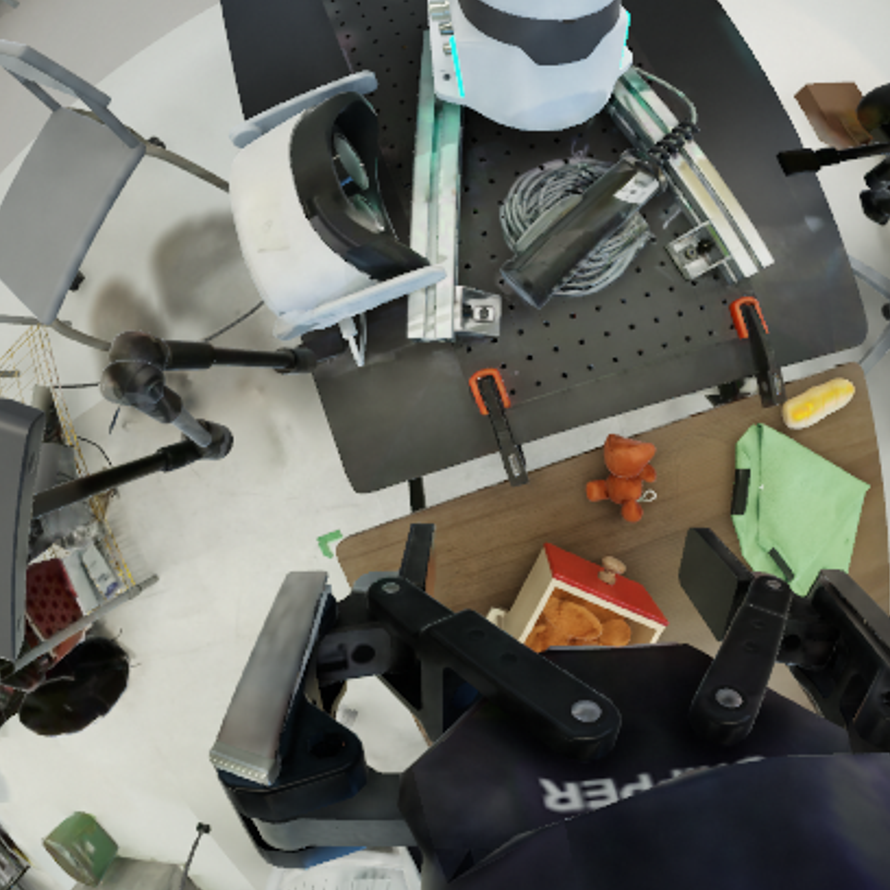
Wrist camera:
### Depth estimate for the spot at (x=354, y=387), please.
47 centimetres

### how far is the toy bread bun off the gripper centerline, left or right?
right: 32 centimetres

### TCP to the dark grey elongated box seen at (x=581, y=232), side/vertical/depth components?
right: 6 centimetres / up: 15 centimetres / forward: 27 centimetres

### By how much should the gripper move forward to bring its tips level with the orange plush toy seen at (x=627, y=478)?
27 centimetres

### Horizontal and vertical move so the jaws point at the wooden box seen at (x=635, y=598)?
right: 12 centimetres / down: 17 centimetres

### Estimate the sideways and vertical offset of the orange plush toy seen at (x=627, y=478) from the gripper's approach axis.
right: 11 centimetres / down: 7 centimetres

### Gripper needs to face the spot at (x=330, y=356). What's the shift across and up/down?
left: 17 centimetres / up: 4 centimetres

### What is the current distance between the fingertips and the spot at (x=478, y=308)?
32 centimetres

